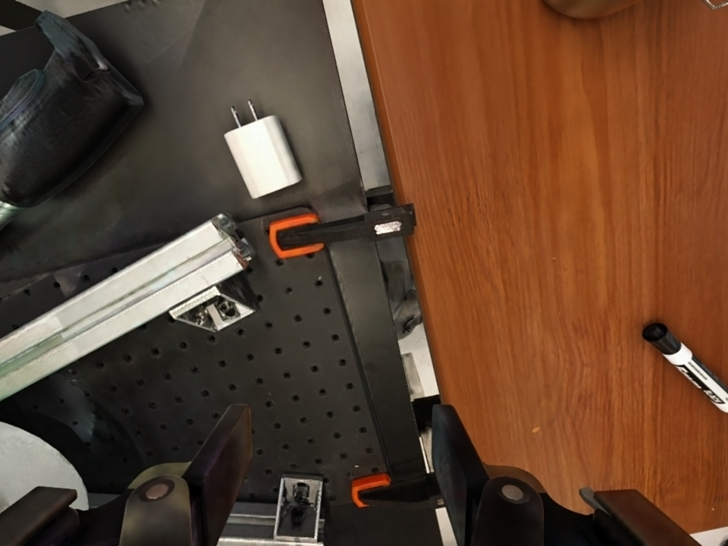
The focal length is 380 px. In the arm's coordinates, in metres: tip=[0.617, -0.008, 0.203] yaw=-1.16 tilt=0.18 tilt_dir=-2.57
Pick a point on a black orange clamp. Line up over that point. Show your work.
Black orange clamp: pixel (391, 218)
Spot straight below the gripper: (343, 258)
Error right in the picture ≈ 0.033 m
Error up in the picture ≈ 0.042 m
Picture right, in the arm's axes = (cos(yaw), sin(yaw)) = (cos(-1.16), sin(-1.16)) = (0.399, -0.917)
Picture up, in the arm's axes = (-sin(yaw), cos(yaw)) = (0.917, 0.399)
Move = error right * picture right + error up * picture up = 0.033 * (0.399, -0.917) + 0.042 * (0.917, 0.399) = (0.052, -0.014) m
Goal = tip + move = (0.617, -0.008) + (0.052, -0.014) = (0.669, -0.022) m
Length of the move = sqrt(0.052^2 + (-0.014)^2) = 0.054 m
Lined up before the move (within 0.02 m)? 0.054 >= 0.02, so no
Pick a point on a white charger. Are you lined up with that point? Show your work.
White charger: pixel (268, 170)
Spot straight below the gripper: (343, 258)
Error right in the picture ≈ -0.051 m
Error up in the picture ≈ 0.073 m
Picture right, in the arm's axes = (cos(yaw), sin(yaw)) = (cos(-1.16), sin(-1.16)) = (0.399, -0.917)
Picture up, in the arm's axes = (-sin(yaw), cos(yaw)) = (0.917, 0.399)
Move = error right * picture right + error up * picture up = -0.051 * (0.399, -0.917) + 0.073 * (0.917, 0.399) = (0.047, 0.076) m
Goal = tip + move = (0.617, -0.008) + (0.047, 0.076) = (0.664, 0.068) m
Length of the move = sqrt(0.047^2 + 0.076^2) = 0.089 m
Lined up (within 0.02 m)? 0.089 >= 0.02, so no
